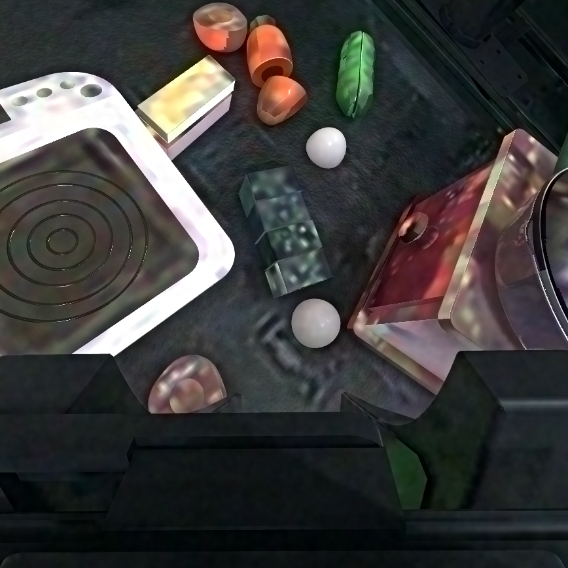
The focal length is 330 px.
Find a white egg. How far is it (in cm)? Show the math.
Location: (319, 318)
Edge pixels: (291, 323), (340, 323)
Apparent span = 340 − 291 = 49 px
Physical span ≈ 3.6 cm
Depth = focal length × physical span ÷ apparent span = 330 × 3.6 ÷ 49 = 24.2 cm
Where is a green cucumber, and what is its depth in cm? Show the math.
Location: (356, 62)
Edge pixels: (353, 117), (358, 30)
Apparent span = √((358 − 353)² + (117 − 30)²) = 87 px
Physical span ≈ 8.2 cm
Depth = focal length × physical span ÷ apparent span = 330 × 8.2 ÷ 87 = 31.1 cm
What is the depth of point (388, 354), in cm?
24.7
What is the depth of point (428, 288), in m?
0.195
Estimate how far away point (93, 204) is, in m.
0.194
